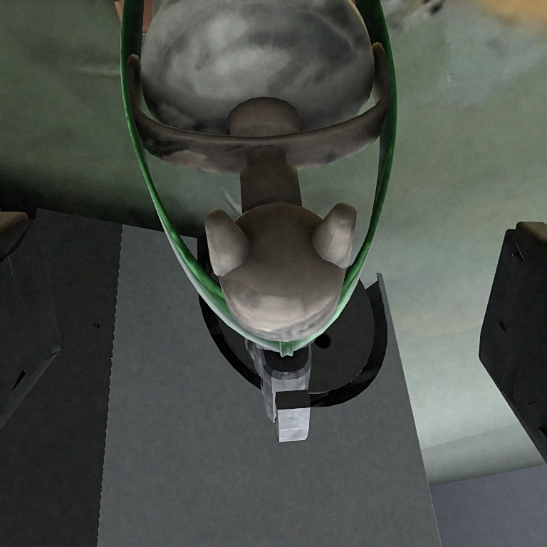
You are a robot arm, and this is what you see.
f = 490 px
Query: Check whether the end effector's approach axis comes within 2 centimetres of the grey rounded container at 324,60. (yes/no)
Result: No.
Query: Looking down from my wrist, is the spot at pixel 28,394 off to my left? (yes/no)
Result: Yes.
Query: What's the fingertip-to-target distance if the target is the spot at pixel 241,155? I need it in cm. Reply in plain English.
Result: Measured from the fingertips, the spot at pixel 241,155 is 12.5 centimetres away.
Query: Check: the spot at pixel 83,305 lies to the left of the end effector? (yes/no)
Result: Yes.
Query: In the wrist-mounted camera's picture, how far above or below the tool's aim does the spot at pixel 83,305 appear? I need it in cm. Reply in plain English.
Result: To line the gripper up with the spot at pixel 83,305 in its own frame, it must move 13.8 centimetres down.
Query: How far is the spot at pixel 28,394 from the tool's pointing line, up or down, in the wrist camera image? I need it in cm. Reply in plain English.
Result: On the wrist cam picture, the spot at pixel 28,394 is away from where the fingers aim, vertically, by 17.0 centimetres down.
Query: Depth of the spot at pixel 28,394 from the viewer? I need it in cm. Reply in plain English.
Result: As far as I can tell, the spot at pixel 28,394 is 32.2 centimetres from the camera.
